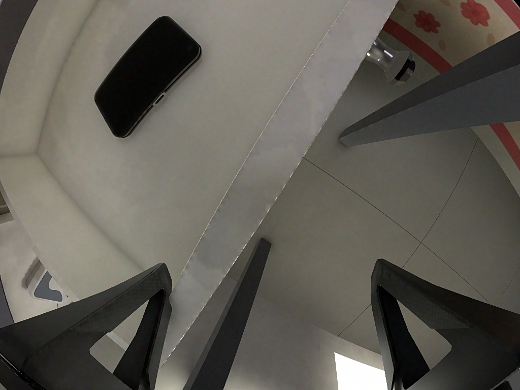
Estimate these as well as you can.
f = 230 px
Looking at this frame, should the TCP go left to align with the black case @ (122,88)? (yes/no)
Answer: Yes.
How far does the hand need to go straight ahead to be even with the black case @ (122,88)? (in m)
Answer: 0.11 m.
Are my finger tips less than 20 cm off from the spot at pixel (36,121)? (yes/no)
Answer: No.
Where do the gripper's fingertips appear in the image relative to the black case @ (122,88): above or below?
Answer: Below.
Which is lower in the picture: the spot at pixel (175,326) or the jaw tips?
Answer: The spot at pixel (175,326).
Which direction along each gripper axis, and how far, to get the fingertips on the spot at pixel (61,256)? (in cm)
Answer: 19 cm left, then 4 cm down, then 3 cm forward.
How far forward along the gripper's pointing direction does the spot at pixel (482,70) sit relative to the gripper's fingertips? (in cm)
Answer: 5 cm.
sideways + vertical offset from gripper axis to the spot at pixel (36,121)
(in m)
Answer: 0.32 m left, then 0.09 m up.
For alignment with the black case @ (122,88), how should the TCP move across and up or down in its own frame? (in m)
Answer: 0.13 m left, then 0.09 m up.
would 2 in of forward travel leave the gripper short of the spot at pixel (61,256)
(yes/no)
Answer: No.
